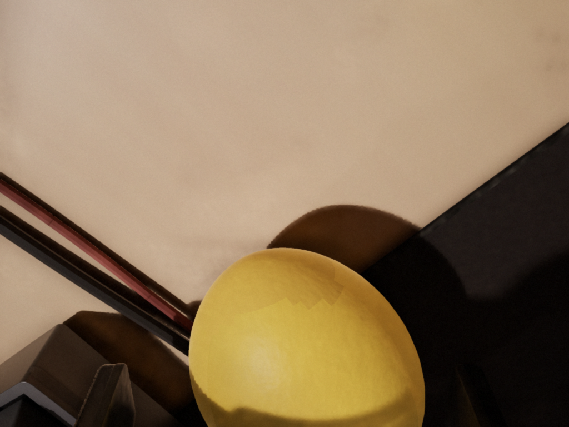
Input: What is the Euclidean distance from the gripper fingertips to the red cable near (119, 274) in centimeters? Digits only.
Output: 5.5
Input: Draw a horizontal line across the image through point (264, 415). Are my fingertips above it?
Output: yes
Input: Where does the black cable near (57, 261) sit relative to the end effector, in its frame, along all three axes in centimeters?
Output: 6.6 left, 2.7 up, 0.9 forward
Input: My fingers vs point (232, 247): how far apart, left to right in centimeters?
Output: 1.7 left
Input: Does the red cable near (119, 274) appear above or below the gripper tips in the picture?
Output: above
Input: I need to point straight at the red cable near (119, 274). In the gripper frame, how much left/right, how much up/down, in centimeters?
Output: 5.0 left, 2.2 up
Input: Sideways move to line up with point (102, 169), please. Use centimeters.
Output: 5.1 left
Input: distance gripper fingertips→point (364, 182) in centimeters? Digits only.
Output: 5.5
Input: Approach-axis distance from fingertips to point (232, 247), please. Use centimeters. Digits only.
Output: 1.4
